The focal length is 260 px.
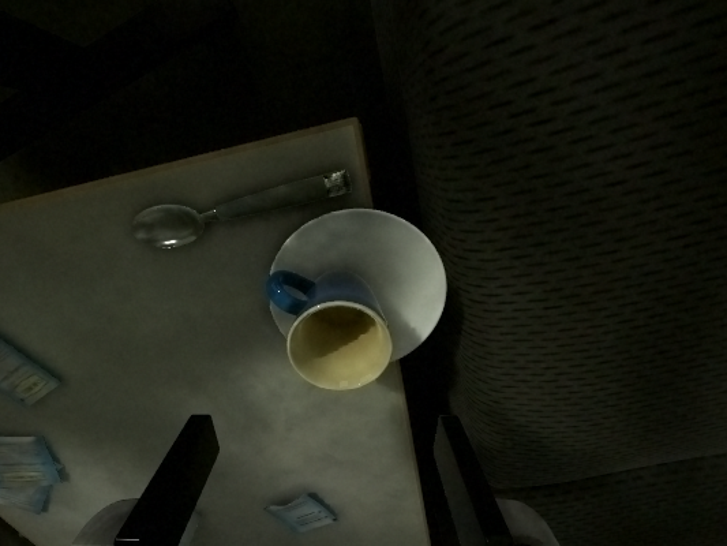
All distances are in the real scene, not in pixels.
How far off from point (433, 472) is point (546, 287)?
3.727 feet

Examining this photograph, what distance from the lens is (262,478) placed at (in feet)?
1.020

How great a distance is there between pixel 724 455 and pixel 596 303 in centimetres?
38.8

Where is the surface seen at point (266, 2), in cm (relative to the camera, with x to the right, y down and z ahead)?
(-19.0, -52.0, 49.1)

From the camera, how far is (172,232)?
0.192 metres

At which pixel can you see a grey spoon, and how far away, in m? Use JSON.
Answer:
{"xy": [168, 232], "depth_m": 0.191}

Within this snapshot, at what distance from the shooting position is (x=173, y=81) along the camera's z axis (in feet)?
1.717

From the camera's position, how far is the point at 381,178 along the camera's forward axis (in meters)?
0.628

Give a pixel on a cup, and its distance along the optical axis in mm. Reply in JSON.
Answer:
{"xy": [362, 347], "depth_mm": 187}

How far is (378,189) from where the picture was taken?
637 millimetres

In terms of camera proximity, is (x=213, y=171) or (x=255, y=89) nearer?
(x=213, y=171)

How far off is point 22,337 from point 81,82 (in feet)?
1.556

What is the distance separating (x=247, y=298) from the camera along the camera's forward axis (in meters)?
0.219

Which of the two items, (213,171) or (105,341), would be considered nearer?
(213,171)

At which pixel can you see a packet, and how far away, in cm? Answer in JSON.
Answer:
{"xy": [8, 374], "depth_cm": 22.8}

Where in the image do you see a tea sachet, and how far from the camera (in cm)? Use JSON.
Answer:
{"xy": [37, 467], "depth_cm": 27.4}

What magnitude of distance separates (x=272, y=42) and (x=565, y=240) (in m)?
0.630

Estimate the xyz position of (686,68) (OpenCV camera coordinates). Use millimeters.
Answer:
(193, -123, 174)

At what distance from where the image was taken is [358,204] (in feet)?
0.643

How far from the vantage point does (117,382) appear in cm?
24.4
